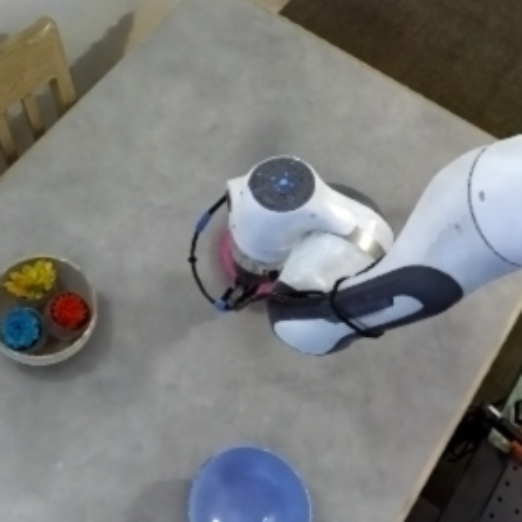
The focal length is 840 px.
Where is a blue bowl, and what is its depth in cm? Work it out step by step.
Pixel: (265, 508)
Edges: (188, 510), (311, 510)
Span in the image = 311 - 188 = 123 px
Real span ≈ 14.9 cm
Distance = focal length * real span / span in the image = 840 * 14.9 / 123 = 101.8 cm
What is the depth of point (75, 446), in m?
1.112
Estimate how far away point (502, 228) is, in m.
0.671
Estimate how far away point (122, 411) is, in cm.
114.0
